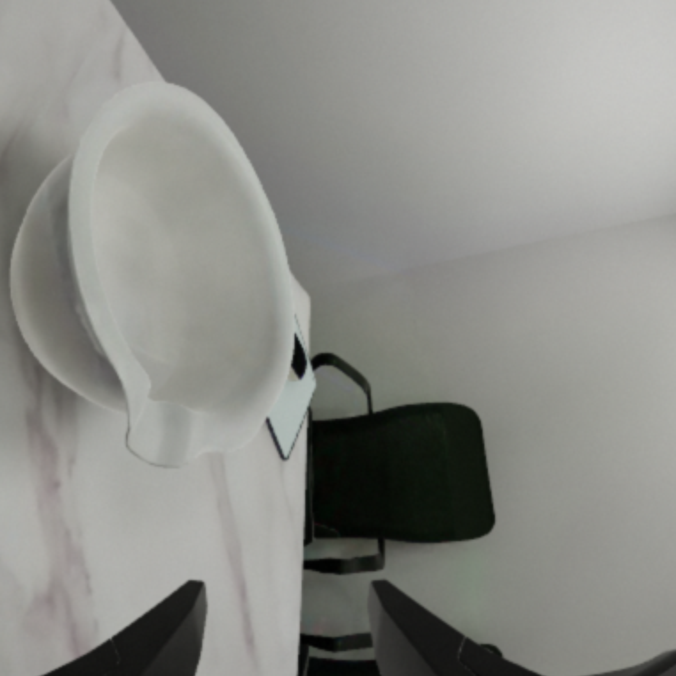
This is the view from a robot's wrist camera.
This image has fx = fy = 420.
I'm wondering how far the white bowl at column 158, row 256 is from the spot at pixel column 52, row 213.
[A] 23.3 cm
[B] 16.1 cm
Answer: [B] 16.1 cm
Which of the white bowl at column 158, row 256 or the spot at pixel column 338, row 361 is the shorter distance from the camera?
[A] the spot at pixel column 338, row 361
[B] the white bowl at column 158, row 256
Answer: [B] the white bowl at column 158, row 256
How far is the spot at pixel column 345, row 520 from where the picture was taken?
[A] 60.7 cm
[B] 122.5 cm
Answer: [B] 122.5 cm
